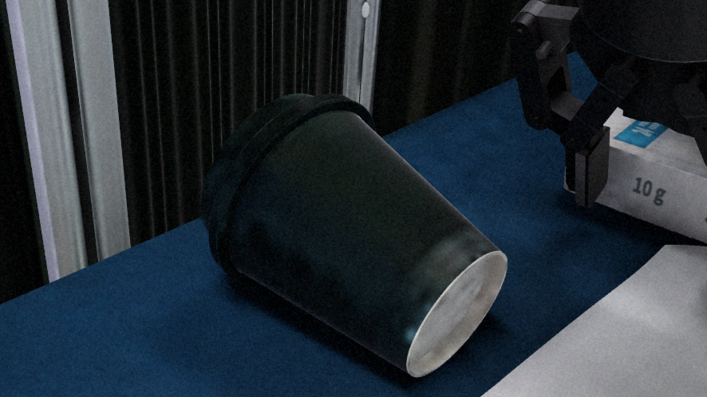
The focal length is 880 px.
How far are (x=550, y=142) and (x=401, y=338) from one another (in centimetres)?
24.9

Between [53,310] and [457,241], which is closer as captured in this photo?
[457,241]

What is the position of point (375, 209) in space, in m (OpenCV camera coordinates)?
(0.008, 0.004, 0.322)

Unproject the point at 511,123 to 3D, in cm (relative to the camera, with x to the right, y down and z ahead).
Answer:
(9.7, -4.6, 54.6)

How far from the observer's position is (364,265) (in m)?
0.317

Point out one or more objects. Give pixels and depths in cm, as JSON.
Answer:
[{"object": "black cup", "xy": [308, 210], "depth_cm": 32.6}]

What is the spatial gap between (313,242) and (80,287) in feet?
0.393

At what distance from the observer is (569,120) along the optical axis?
0.401 meters

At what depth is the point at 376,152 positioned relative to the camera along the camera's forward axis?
34.2 cm

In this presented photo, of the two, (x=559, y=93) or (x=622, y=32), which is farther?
(x=559, y=93)

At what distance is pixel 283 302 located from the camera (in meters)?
0.380

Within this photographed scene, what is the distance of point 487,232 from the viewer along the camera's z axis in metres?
0.438

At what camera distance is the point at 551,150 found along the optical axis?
0.518m

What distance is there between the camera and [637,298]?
1.287 ft

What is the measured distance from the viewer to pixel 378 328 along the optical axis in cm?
31.9

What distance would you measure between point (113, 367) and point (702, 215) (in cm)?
28.4

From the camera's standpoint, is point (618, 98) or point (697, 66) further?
point (618, 98)

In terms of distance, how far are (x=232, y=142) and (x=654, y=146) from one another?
224 millimetres
